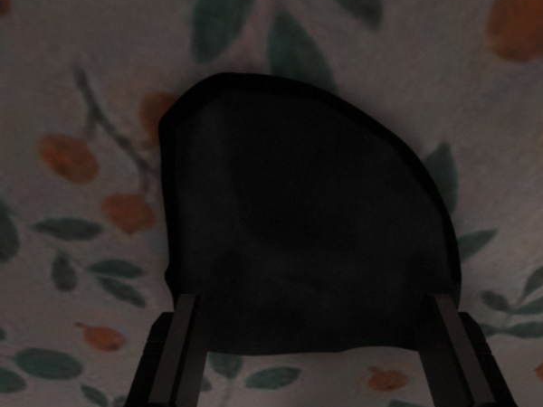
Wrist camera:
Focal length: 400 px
How far from the camera would you say pixel (519,30) is?
A. 81mm
B. 122mm
C. 54mm

B

left/right distance from the fingertips to pixel (519,30)
A. right: 63mm
B. left: 63mm

A

how much to nudge the hand left or right for pixel (284,390)

Left: 11mm.

What's the approach distance from the fingertips to pixel (284,390)?
A. 59mm
B. 84mm
C. 42mm
D. 118mm

C

